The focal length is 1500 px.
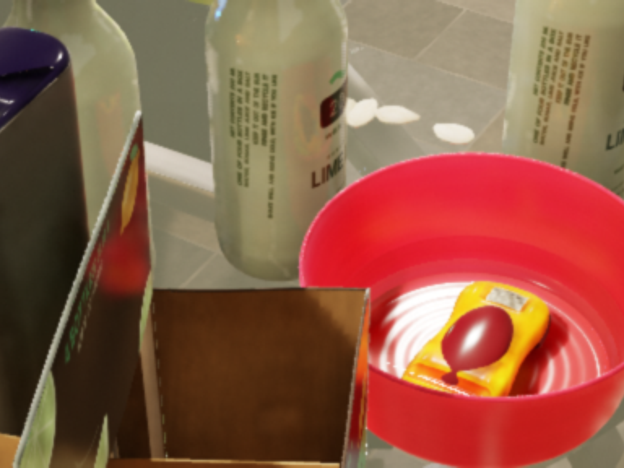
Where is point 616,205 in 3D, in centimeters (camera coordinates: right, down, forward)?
(10.4, -1.0, 51.2)

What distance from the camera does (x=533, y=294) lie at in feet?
1.724

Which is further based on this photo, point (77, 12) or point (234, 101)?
point (234, 101)

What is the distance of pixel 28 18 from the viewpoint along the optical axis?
463mm

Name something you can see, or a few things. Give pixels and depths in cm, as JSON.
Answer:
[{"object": "spilt seed", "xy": [449, 135], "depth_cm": 61.5}]

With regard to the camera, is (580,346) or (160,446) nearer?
(160,446)

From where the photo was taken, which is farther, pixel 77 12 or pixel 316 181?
pixel 316 181

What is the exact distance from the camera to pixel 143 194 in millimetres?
360

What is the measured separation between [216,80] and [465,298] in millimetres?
113

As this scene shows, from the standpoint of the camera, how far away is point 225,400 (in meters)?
0.408

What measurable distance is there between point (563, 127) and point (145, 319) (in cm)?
21.4

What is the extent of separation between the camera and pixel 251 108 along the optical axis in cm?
49.9

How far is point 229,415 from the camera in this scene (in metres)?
0.412

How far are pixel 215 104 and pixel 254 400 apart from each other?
0.450 ft

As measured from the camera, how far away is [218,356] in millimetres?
397

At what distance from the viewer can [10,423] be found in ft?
1.160

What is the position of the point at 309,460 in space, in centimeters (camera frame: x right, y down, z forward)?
(-0.1, 6.4, 42.5)

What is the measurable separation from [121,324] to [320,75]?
0.174m
